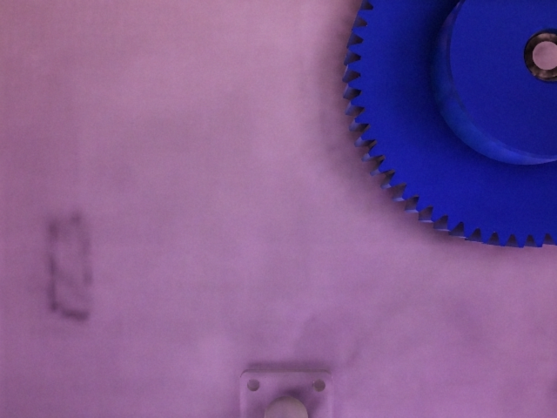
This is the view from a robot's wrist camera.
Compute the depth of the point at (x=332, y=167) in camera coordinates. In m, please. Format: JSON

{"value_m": 0.114}

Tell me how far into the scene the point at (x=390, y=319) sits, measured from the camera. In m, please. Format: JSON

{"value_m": 0.113}

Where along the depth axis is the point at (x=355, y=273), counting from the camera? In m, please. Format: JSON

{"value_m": 0.113}

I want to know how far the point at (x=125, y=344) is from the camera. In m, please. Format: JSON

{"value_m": 0.114}

